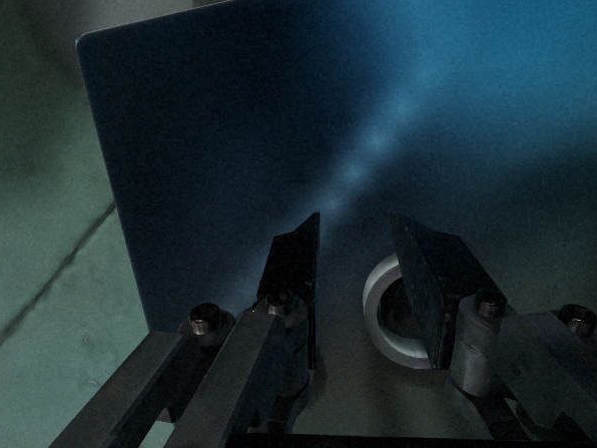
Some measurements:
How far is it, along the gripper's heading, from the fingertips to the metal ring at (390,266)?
~0.7 in.
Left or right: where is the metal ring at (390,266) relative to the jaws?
Right.
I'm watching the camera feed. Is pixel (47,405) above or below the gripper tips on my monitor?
Below.
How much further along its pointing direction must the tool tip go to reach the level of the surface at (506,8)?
~2.7 in.
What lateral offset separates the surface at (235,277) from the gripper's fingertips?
2.4 in left.
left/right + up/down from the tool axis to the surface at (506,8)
2.8 in right, 3.0 in up.
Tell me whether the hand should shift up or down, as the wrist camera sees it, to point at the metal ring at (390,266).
Down.
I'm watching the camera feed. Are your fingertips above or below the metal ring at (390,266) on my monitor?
Above.
